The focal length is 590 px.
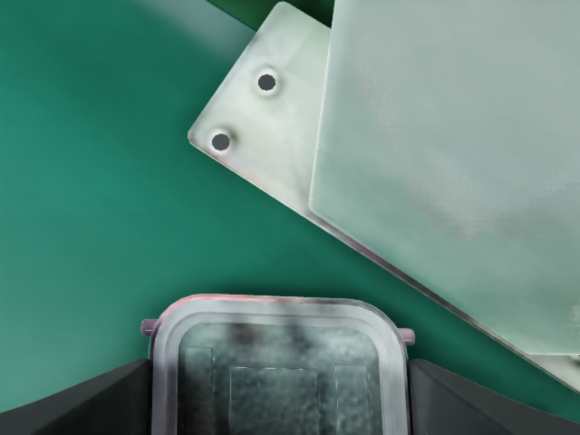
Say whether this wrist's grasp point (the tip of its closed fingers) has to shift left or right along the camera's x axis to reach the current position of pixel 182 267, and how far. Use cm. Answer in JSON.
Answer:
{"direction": "left", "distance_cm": 2.1}

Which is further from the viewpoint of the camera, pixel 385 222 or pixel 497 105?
pixel 385 222

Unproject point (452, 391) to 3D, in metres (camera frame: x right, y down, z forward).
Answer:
(0.022, 0.024, 0.080)

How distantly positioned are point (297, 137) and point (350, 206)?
0.032 metres

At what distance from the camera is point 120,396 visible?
0.087m

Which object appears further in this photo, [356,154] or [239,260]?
[239,260]

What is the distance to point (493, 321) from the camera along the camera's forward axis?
0.111 metres

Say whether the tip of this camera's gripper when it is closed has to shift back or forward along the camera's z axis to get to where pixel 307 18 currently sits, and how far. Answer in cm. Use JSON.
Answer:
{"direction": "forward", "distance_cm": 2.5}

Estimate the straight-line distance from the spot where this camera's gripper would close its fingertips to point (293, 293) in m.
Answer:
0.022

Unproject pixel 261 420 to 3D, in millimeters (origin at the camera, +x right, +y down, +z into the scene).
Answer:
(-5, 36, 104)

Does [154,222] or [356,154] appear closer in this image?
[356,154]

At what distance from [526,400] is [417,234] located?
0.052m

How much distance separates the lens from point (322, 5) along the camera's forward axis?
14.2cm

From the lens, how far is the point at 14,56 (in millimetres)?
136

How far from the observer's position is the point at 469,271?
9.3cm

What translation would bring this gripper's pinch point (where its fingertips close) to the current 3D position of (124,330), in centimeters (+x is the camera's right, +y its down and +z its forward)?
(-3.3, -0.8, 1.3)

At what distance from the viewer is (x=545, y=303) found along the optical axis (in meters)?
0.084

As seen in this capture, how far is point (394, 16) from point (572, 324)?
0.195 feet

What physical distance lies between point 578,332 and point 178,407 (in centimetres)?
6.7

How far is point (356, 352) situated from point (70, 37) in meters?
0.097

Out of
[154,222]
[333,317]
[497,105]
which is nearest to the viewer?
[497,105]

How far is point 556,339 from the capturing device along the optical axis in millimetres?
96

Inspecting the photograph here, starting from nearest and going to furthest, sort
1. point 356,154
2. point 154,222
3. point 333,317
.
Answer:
point 356,154 < point 333,317 < point 154,222

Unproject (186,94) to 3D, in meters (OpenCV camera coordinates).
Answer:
(-0.024, -0.028, 0.134)

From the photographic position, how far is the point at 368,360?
4.23 inches

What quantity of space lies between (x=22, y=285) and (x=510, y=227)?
10.0cm

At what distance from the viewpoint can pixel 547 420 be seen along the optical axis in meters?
0.067
